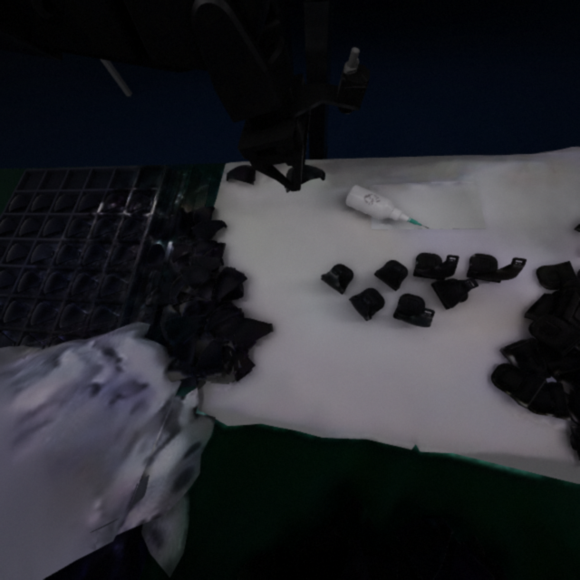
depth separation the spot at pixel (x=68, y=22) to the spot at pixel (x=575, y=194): 173 mm
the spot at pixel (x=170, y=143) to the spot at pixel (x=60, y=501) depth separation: 1458 mm
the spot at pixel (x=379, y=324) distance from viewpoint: 334 mm
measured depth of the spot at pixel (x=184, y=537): 268 mm
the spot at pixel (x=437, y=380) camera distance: 304 mm
